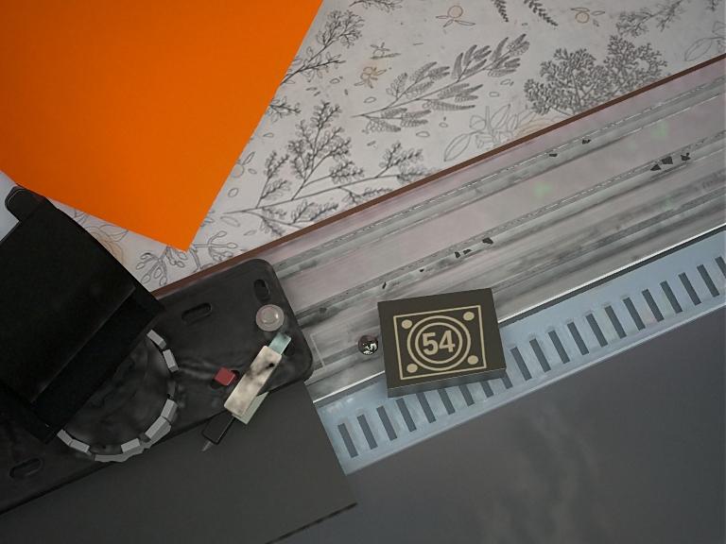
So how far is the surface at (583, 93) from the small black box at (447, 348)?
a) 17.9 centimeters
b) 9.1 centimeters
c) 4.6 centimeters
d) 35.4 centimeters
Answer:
a
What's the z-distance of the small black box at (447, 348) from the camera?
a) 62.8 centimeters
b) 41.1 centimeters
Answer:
a
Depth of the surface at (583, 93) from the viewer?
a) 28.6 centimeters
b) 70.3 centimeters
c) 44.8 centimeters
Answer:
b
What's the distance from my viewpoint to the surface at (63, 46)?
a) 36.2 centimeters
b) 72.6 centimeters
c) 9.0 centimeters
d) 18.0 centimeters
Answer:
b
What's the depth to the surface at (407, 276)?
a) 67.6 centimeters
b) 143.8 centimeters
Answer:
a
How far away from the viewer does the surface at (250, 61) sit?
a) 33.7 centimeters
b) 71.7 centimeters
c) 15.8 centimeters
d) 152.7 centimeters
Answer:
b
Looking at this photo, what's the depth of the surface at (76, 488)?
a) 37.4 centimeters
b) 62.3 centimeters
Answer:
b
